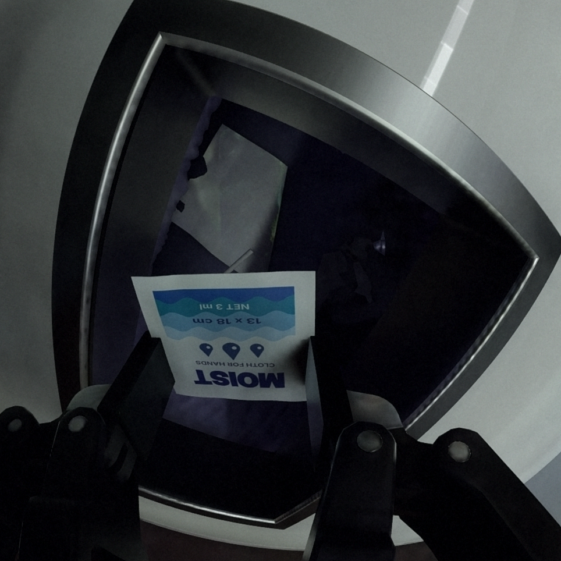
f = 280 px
distance camera to the surface at (68,393) - 0.108 m
farther from camera (the flat paper sheet located at (241,206) vs the surface at (61,334)) - the flat paper sheet located at (241,206)
Euclidean the flat paper sheet located at (241,206)–the surface at (385,158) - 0.333 m
nearer the camera, the surface at (556,156) or the surface at (157,199) - the surface at (556,156)
